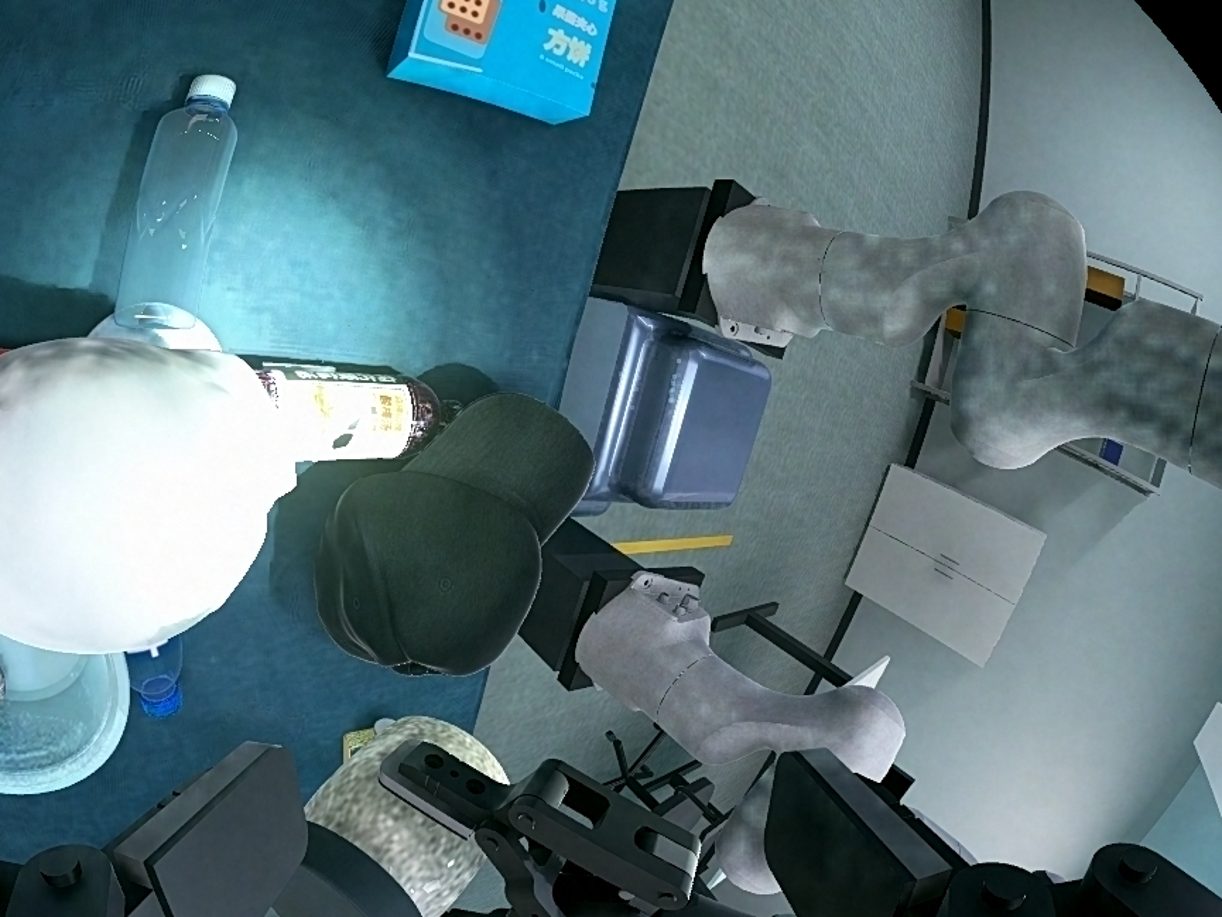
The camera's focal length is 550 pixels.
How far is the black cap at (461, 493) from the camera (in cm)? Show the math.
Physical span ~ 22.4 cm
Edges: (380, 664), (510, 391)
Span in the image = sqrt((510 - 380)**2 + (664 - 391)**2) = 302 px
Depth = focal length * physical span / span in the image = 550 * 22.4 / 302 = 40.8 cm
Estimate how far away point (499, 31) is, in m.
0.280
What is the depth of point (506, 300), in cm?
45.2
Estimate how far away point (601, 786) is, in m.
0.157
